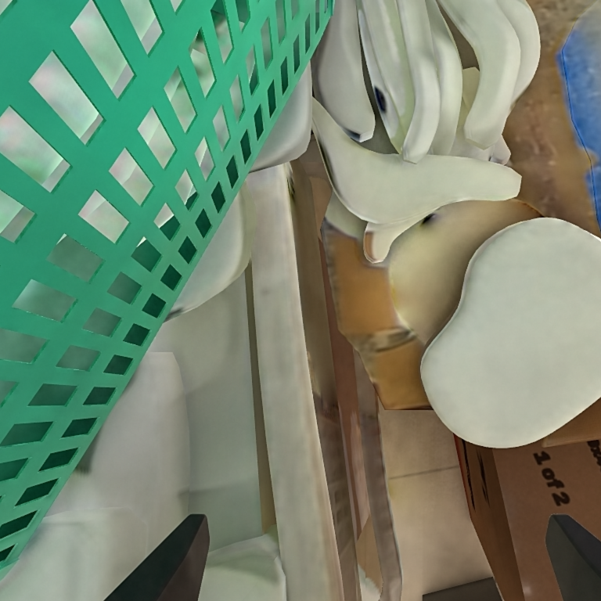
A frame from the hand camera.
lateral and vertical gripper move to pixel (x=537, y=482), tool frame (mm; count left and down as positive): [-151, 177]
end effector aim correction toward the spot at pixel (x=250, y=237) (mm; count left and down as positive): [61, -40]
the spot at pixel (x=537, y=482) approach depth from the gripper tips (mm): 216
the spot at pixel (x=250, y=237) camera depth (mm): 258
